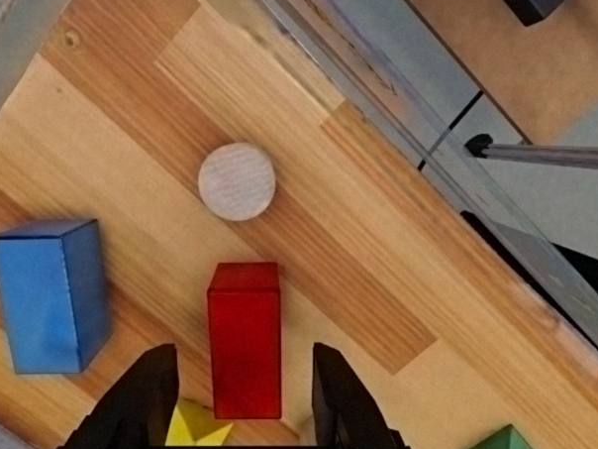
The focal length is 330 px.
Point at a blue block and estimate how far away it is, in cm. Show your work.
Pixel: (62, 297)
Edges: (41, 219), (61, 373)
Size in pixels = √((61 − 41)² + (373 − 219)²) = 155 px
Real size ≈ 6.6 cm
Depth = focal length × real size / size in pixels = 330 × 6.6 / 155 = 14.1 cm
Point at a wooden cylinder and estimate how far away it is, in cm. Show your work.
Pixel: (240, 183)
Edges: (236, 142), (236, 221)
Size in pixels = 221 − 142 = 79 px
Real size ≈ 2.8 cm
Depth = focal length × real size / size in pixels = 330 × 2.8 / 79 = 11.7 cm
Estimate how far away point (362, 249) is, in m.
0.154
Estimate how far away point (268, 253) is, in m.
0.155
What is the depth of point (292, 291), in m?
0.159
